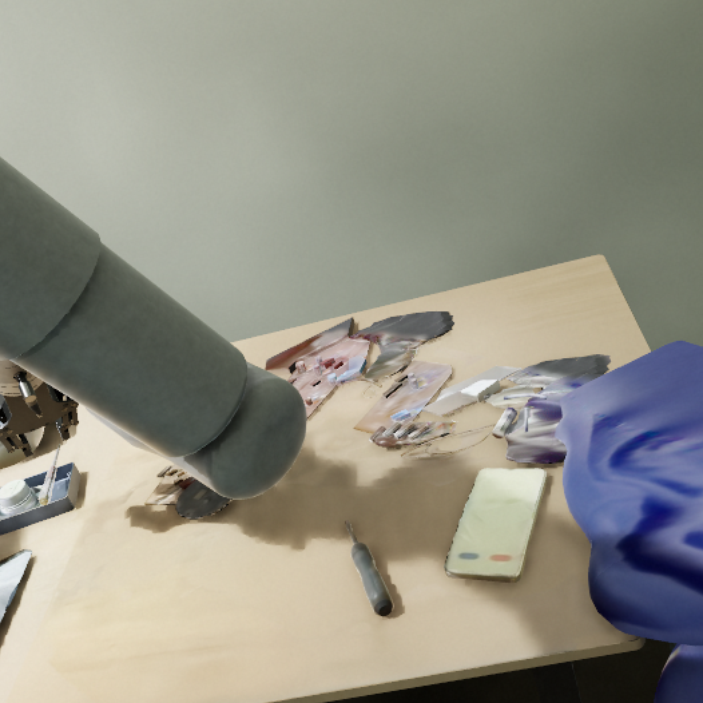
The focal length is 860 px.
From this vantage point, how far off is the phone at pixel (512,520), in mm? Reply in plain English.
The phone at pixel (512,520) is at a depth of 830 millimeters.

What is the depth value of the surface at (358,418), in mm? Reply in plain English.
In camera coordinates, the surface at (358,418) has a depth of 1069 millimeters.

Roughly how far is the phone at pixel (512,520) from the surface at (11,261) in the actual scene, in mm? Reply in plain English.
distance from the phone at pixel (512,520) to the surface at (11,261) is roughly 551 millimeters

Say the depth of the surface at (294,370). In mm, please. Reply in plain English.
The camera is separated from the surface at (294,370) by 1206 millimeters.

How far is it from the surface at (670,194) over to the surface at (467,63), in mm? Reply in plain English.
The distance from the surface at (670,194) to the surface at (467,63) is 490 millimeters.

Between the surface at (11,261) and the surface at (670,194), which is further from where the shot was taken? Reply in plain English.
From the camera's viewpoint, the farther of the surface at (670,194) and the surface at (11,261) is the surface at (670,194).

